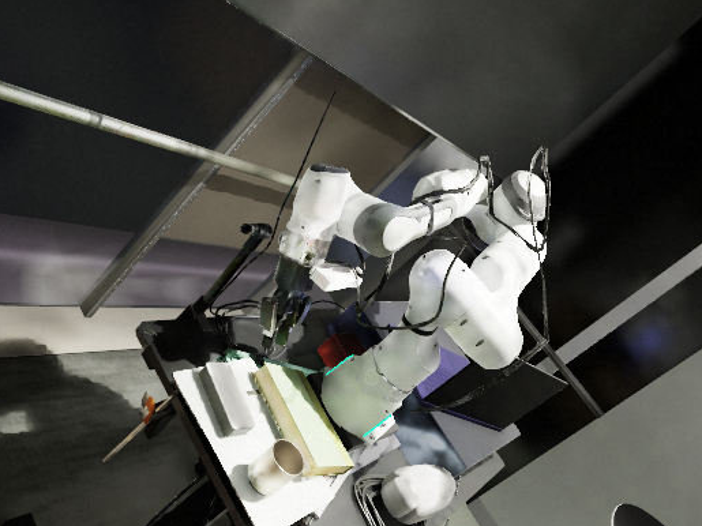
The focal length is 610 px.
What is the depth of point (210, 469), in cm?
100.7
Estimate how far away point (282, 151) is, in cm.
220.9
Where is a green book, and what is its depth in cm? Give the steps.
Location: (300, 425)
Edge pixels: (274, 364), (329, 475)
Size in pixels = sqrt((329 - 274)**2 + (475 - 364)**2) = 124 px
Actual size ~ 22.5 cm
Depth = focal length * actual size / size in pixels = 610 * 22.5 / 124 = 110.7 cm
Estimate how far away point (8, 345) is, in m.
2.012
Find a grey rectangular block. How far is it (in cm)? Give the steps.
Location: (224, 387)
Edge pixels: (211, 362), (241, 434)
Size in pixels = sqrt((241 - 211)**2 + (434 - 362)**2) = 78 px
Actual size ~ 13.1 cm
Depth = focal length * actual size / size in pixels = 610 * 13.1 / 78 = 102.4 cm
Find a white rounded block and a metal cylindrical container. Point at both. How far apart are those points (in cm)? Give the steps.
White rounded block: at (404, 498), depth ~ 120.4 cm
Metal cylindrical container: at (267, 478), depth ~ 93.3 cm
Difference across the image ~ 27.0 cm
Depth difference = 120.4 - 93.3 = 27.1 cm
Straight-line distance = sqrt(difference across the image**2 + depth difference**2) = sqrt(27.0**2 + 27.1**2) = 38.3 cm
